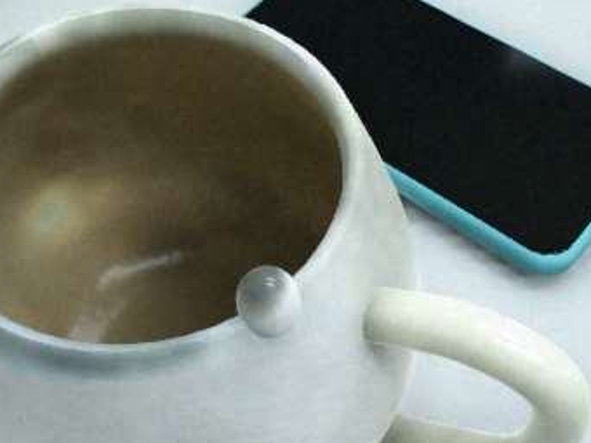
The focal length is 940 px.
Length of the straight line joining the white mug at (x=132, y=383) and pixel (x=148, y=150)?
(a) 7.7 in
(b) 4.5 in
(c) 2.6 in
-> b
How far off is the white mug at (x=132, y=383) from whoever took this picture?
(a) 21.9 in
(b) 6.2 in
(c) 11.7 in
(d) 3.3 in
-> b
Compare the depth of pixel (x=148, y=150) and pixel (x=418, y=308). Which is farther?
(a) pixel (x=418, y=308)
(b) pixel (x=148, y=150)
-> b
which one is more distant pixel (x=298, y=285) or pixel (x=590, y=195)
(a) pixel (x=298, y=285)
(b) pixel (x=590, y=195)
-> b
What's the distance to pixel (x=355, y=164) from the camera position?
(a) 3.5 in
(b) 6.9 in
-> b
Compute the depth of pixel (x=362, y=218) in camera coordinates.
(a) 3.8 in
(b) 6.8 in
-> b
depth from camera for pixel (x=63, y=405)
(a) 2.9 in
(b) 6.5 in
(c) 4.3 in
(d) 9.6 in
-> b
